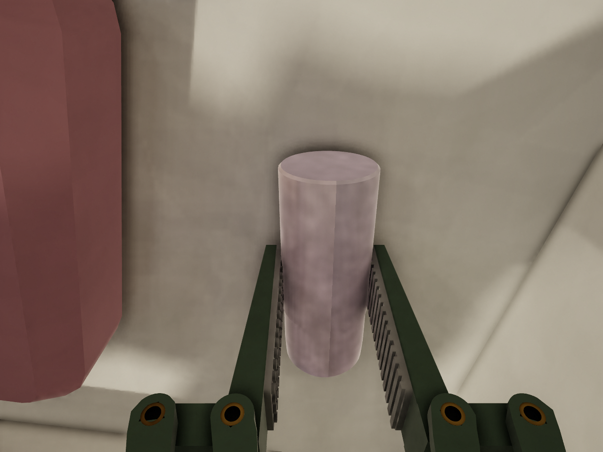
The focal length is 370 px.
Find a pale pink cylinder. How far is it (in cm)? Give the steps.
Location: (321, 342)
Edges: (329, 150), (329, 377)
Apparent size = 377 - 150 = 227 px
Real size ~ 9.8 cm
Depth = focal length * real size / apparent size = 370 * 9.8 / 227 = 16.0 cm
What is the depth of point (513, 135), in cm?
15.7
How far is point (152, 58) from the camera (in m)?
0.141
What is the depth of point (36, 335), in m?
0.129
